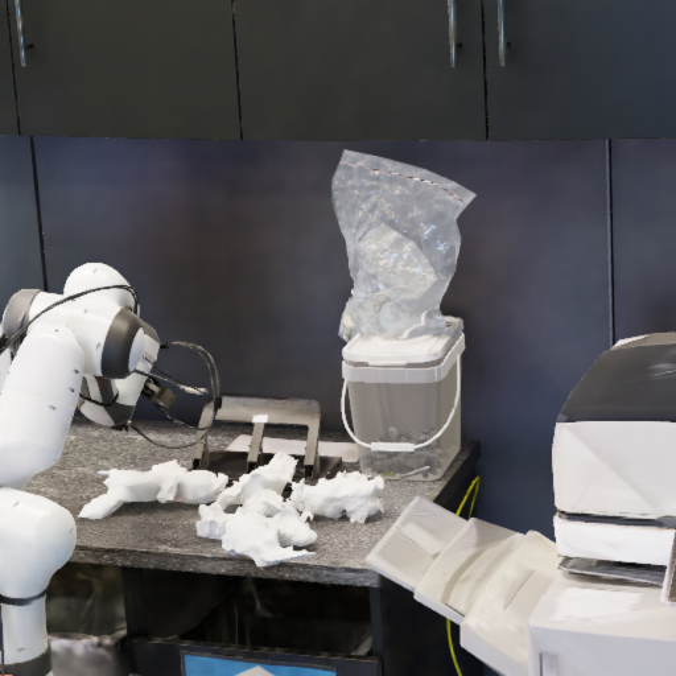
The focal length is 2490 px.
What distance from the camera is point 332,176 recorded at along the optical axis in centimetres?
466.3

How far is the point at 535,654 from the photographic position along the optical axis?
3810mm

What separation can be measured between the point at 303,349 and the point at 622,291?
25.43 inches

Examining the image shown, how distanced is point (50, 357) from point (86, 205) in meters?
1.261

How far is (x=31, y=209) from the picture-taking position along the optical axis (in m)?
4.890

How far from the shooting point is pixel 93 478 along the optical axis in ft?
15.250

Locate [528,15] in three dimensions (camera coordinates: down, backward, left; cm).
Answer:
(-53.4, -411.2, -31.6)

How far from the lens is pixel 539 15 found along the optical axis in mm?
4107

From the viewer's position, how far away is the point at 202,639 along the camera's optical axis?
177.20 inches

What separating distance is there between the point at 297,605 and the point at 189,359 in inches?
21.36

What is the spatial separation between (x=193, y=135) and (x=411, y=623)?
3.096 ft

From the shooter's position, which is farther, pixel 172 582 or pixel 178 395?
pixel 178 395

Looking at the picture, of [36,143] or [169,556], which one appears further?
[36,143]

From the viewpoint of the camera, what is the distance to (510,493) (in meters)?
4.743

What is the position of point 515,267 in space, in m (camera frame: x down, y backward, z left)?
(-0.131, -4.600, -0.329)

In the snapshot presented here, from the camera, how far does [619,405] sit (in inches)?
153.21

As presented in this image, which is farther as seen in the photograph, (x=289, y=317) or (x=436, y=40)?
(x=289, y=317)

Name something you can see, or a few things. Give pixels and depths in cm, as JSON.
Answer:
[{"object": "clear plastic bag", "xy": [379, 193], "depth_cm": 451.9}, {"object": "off-white stepped slabs", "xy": [431, 520], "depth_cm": 422.4}, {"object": "white crumpled paper", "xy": [188, 490], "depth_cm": 445.9}, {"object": "clear bucket", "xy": [409, 446], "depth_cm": 450.0}]
